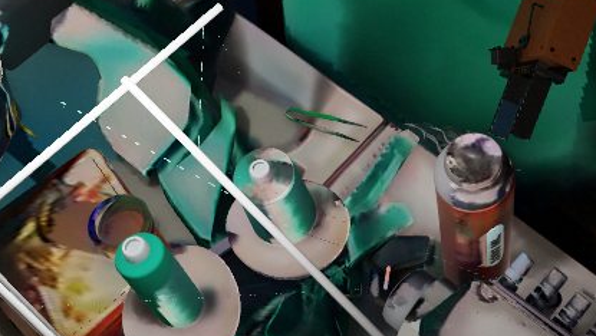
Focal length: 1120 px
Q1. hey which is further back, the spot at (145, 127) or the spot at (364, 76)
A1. The spot at (364, 76)

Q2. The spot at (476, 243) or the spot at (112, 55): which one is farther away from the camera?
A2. The spot at (112, 55)

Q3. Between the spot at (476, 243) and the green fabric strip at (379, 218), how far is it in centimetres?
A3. 23 cm

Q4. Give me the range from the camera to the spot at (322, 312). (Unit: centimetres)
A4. 133 cm

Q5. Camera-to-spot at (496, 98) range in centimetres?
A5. 166 cm

